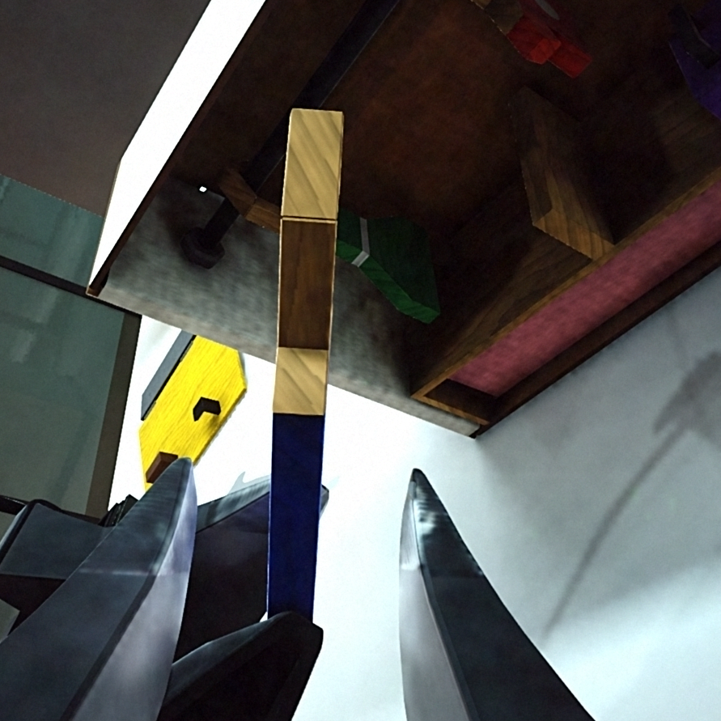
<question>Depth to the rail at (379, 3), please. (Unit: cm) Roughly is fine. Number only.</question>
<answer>20</answer>
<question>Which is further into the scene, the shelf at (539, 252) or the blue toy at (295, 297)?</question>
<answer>shelf</answer>
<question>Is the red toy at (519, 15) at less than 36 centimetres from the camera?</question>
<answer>Yep</answer>
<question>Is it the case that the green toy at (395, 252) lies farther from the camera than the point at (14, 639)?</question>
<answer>Yep</answer>
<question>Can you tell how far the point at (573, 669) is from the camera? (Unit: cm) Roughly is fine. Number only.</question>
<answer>24</answer>
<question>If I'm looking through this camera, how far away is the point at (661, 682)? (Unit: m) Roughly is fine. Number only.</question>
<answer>0.22</answer>
